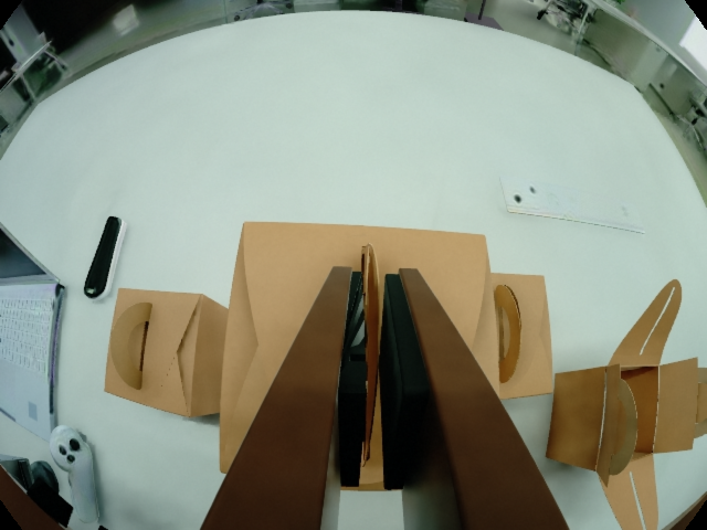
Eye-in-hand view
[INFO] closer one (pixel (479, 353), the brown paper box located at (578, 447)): pixel (479, 353)
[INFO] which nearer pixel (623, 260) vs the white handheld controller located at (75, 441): the white handheld controller located at (75, 441)
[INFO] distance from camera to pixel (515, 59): 47.4 cm
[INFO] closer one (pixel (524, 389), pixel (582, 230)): pixel (524, 389)
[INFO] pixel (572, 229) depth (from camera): 31.0 cm
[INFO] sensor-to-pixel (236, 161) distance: 35.1 cm
